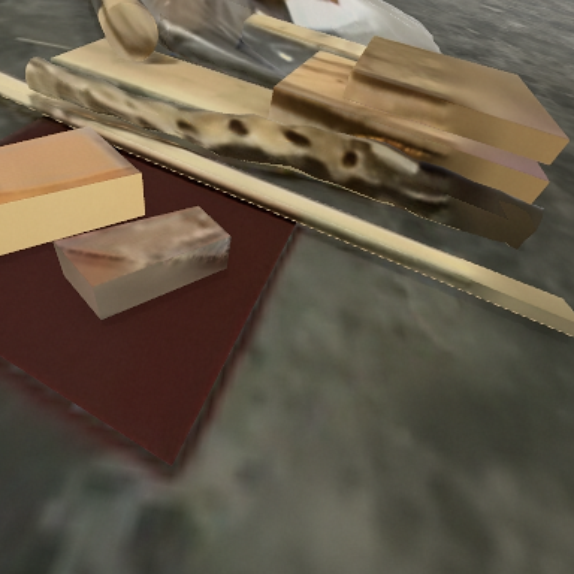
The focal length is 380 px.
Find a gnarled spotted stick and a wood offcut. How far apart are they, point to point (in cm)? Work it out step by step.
Gnarled spotted stick: at (301, 145), depth ≈ 14.9 cm
Wood offcut: at (501, 96), depth ≈ 16.2 cm
Offset in the image plane ≈ 9.1 cm
Depth offset = 16.2 − 14.9 = 1.3 cm
Total distance = √(offset in the image plane² + depth offset²) = √(9.1² + 1.3²) = 9.2 cm
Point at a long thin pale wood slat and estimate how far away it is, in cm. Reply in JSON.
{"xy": [133, 136], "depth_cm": 15.0}
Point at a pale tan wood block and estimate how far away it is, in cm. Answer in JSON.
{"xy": [60, 199], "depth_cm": 10.7}
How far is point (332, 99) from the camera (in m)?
0.16
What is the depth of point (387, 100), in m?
0.16
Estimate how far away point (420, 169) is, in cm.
15.0
